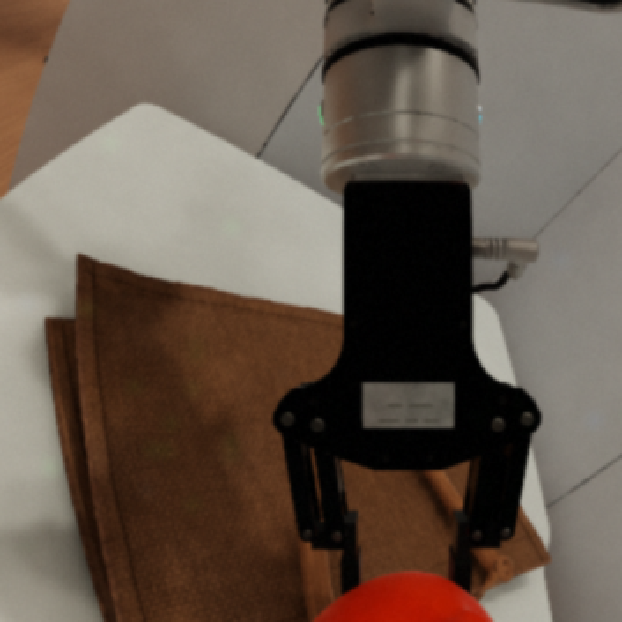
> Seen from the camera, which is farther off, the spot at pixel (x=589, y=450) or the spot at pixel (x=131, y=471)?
The spot at pixel (x=589, y=450) is deeper.
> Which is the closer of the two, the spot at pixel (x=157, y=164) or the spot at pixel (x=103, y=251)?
The spot at pixel (x=103, y=251).
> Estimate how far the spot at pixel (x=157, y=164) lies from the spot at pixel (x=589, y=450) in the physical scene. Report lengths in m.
That's roughly 0.552 m.
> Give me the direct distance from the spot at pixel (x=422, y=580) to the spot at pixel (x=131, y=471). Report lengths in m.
That's roughly 0.170 m.
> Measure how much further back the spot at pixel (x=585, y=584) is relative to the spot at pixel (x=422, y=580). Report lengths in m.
Something like 0.236 m.
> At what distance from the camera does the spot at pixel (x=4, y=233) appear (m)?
I'd say 0.379 m.
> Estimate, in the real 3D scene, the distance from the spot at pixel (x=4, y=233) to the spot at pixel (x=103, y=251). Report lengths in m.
Looks like 0.085 m.
